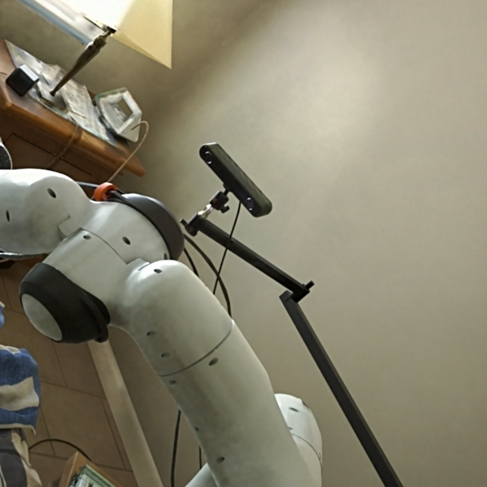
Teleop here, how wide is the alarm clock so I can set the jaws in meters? roughly 0.08 m
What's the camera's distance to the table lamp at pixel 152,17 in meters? The depth is 2.58 m.
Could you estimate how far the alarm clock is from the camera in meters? Approximately 2.58 m.
